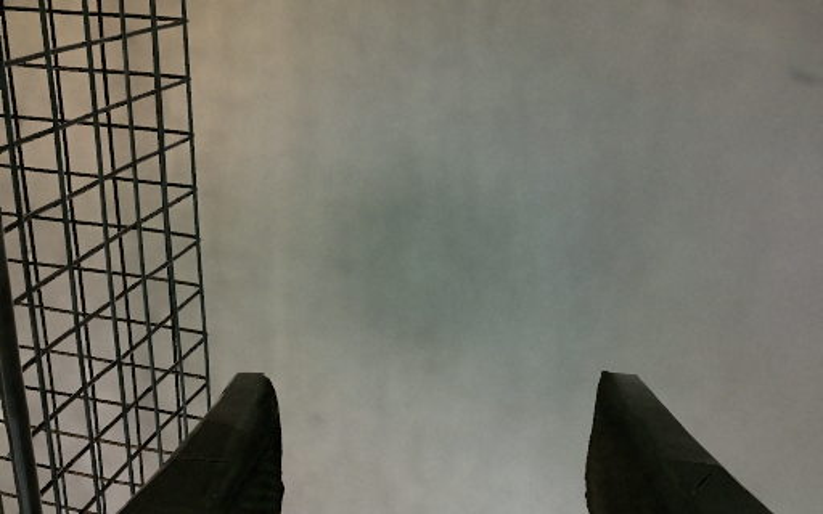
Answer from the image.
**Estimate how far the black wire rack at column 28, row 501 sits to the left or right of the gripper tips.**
Left by 6.9 centimeters

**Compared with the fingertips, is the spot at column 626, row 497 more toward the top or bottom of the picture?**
Bottom

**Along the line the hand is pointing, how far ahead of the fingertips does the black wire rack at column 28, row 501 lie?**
About 1.1 centimeters

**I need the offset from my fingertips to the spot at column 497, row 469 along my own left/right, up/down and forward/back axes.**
Right by 2.2 centimeters / down by 10.3 centimeters / forward by 10.6 centimeters

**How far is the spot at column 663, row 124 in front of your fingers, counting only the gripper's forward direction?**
About 11.2 centimeters

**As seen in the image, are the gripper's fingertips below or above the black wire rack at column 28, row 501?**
Above

